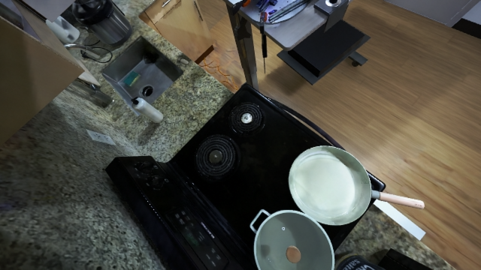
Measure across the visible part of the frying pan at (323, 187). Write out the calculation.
True span ≈ 23.0 cm
Edges: (332, 224), (366, 172)
Apparent span = √((366 − 332)² + (224 − 172)²) = 62 px
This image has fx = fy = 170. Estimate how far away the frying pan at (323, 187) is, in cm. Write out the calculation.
Depth = focal length × true span / apparent span = 170 × 23.0 / 62 = 63.1 cm
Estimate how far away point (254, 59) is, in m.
1.216
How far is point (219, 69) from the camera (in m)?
2.070
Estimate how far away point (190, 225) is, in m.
0.546
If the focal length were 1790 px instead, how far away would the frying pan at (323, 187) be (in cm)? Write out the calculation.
Depth = focal length × true span / apparent span = 1790 × 23.0 / 62 = 664.0 cm
